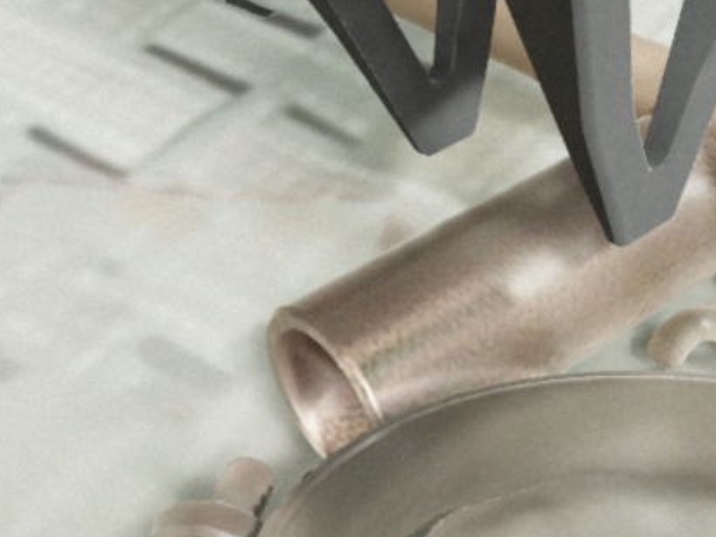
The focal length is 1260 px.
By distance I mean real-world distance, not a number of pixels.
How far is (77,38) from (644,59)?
165mm

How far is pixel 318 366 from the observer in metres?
0.24

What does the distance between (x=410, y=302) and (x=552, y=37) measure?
6.3 centimetres

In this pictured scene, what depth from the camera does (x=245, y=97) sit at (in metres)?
0.34

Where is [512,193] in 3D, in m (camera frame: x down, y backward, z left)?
(-0.015, -0.249, -0.031)

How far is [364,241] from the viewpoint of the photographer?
28.6 cm

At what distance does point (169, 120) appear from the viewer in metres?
0.33

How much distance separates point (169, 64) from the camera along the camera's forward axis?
34.8cm

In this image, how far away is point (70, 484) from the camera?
24.3cm

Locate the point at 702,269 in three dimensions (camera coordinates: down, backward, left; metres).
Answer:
(0.000, -0.258, -0.072)

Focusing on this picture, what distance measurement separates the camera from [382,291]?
0.23 metres

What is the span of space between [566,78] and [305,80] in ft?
0.53

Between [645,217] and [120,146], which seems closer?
[645,217]

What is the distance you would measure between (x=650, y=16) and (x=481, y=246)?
0.15m

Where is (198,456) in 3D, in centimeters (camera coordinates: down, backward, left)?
(3.6, -24.8, 3.1)

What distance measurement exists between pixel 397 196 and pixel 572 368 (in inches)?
2.69

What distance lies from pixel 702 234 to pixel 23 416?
5.56 inches

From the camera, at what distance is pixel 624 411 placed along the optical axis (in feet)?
0.70

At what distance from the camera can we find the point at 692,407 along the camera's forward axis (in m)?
0.21
